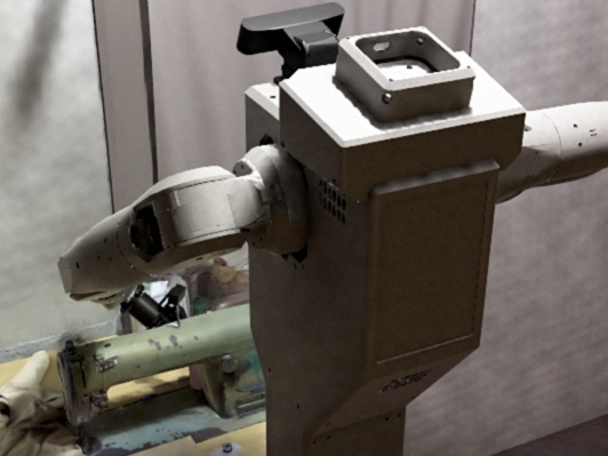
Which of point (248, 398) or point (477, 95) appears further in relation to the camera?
point (248, 398)

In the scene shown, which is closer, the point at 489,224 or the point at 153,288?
the point at 489,224

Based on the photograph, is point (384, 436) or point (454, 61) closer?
point (454, 61)

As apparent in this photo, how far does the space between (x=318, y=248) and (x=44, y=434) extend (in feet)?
3.218

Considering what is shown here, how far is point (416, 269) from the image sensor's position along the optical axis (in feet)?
4.158

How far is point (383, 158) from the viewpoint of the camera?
3.864 ft

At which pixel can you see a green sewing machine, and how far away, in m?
[213,416], 2.134 m

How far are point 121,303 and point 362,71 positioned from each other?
3.766 ft

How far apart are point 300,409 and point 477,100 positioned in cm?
56.7

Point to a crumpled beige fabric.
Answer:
(16,407)

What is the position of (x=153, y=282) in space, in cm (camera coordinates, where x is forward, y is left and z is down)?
(230.2, 34.2, 12.5)

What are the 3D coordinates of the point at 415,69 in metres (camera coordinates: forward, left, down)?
(1.285, -0.141, -0.201)

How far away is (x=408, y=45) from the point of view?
129.5 centimetres

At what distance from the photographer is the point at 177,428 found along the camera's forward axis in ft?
6.890

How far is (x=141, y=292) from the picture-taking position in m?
2.144

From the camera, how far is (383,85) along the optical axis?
46.01 inches

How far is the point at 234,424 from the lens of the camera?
83.12 inches

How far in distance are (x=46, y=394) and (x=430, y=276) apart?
3.758 ft

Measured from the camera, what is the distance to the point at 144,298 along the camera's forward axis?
84.62 inches
